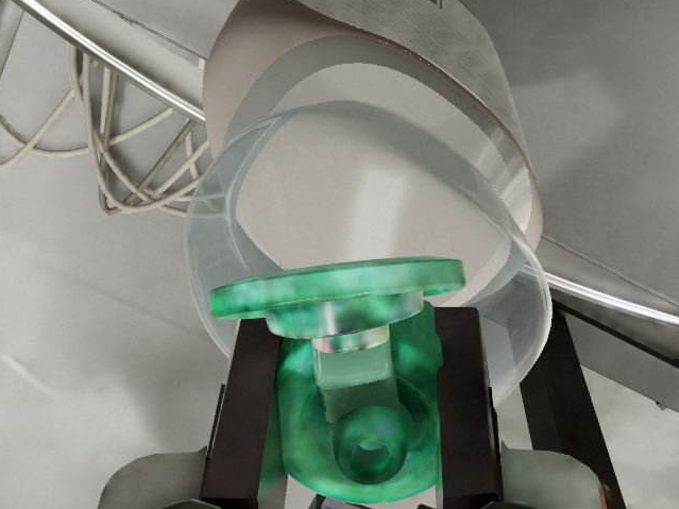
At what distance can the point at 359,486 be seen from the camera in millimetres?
140

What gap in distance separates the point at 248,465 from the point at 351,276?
0.109 ft

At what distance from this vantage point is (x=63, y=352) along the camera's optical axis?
1462 millimetres

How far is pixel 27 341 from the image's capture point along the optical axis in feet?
4.78

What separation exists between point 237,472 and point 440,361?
0.03 metres

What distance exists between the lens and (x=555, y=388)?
111.7 centimetres

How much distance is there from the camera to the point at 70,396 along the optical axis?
1.49 meters

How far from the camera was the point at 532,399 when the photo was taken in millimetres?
1131

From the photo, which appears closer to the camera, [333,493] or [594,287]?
[333,493]

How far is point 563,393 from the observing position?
111.6cm

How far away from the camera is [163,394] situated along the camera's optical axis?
4.874ft

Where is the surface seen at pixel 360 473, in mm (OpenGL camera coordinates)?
(3, -29, -131)

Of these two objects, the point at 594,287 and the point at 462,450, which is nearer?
the point at 462,450

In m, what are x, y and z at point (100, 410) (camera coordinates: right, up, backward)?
(-0.354, -0.233, -1.502)

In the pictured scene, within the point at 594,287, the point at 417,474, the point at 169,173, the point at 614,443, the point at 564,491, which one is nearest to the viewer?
the point at 564,491

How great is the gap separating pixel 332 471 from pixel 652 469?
148.0cm

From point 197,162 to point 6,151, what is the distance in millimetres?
245
